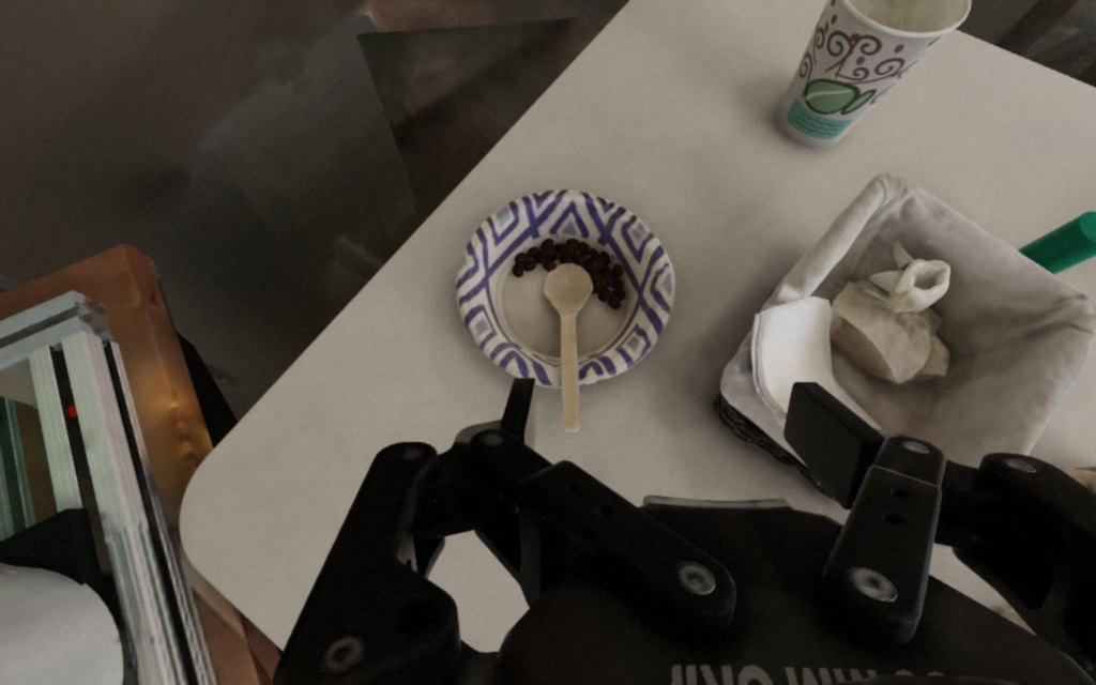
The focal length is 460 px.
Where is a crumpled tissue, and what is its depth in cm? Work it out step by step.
Position in the image: (904, 323)
Opposite edges: (862, 367), (913, 259)
Apparent size = √((913 - 862)² + (367 - 259)²) = 119 px
True size ≈ 8.2 cm
Depth = focal length × true size / apparent size = 460 × 8.2 / 119 = 31.7 cm
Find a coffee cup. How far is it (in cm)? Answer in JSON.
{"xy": [887, 30], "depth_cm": 29.5}
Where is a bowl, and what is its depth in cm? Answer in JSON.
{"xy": [496, 319], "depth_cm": 33.2}
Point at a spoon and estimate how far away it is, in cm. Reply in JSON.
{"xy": [568, 305], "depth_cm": 34.0}
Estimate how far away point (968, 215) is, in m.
0.38
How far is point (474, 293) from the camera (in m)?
0.32
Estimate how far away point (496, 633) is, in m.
0.28
